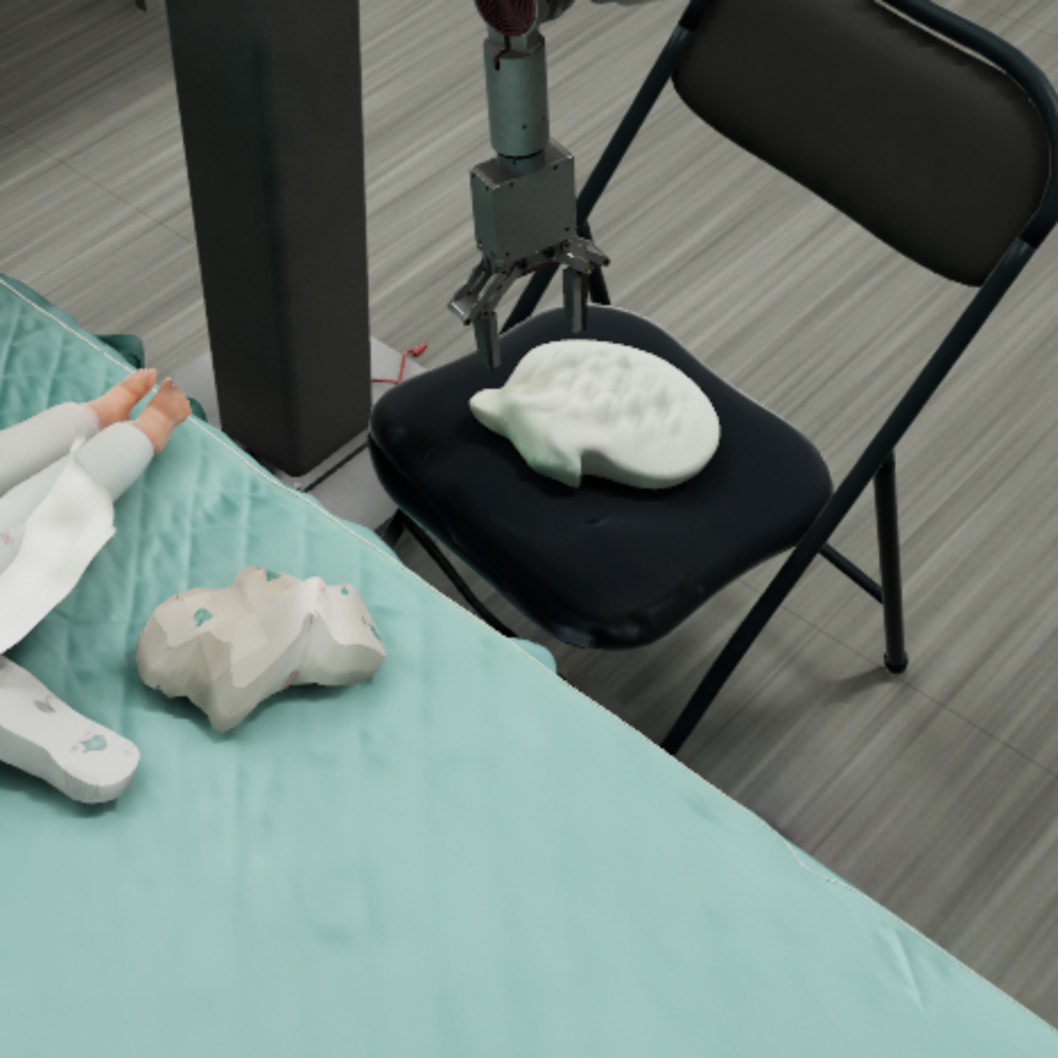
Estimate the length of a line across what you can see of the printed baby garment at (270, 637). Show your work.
Real size ≈ 17.7 cm
Endpoints: (144, 682), (363, 604)
Size in the image = √((363 − 144)² + (682 − 604)²) = 232 px
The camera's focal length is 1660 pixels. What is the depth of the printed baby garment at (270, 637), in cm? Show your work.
Distance from the camera = focal length × real size / size in the image = 1660 × 17.7 / 232 = 126.6 cm
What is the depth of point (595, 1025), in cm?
109.5
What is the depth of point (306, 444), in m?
2.192
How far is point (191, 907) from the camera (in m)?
1.156
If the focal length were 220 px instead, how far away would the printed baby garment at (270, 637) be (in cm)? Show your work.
Distance from the camera = focal length × real size / size in the image = 220 × 17.7 / 232 = 16.8 cm
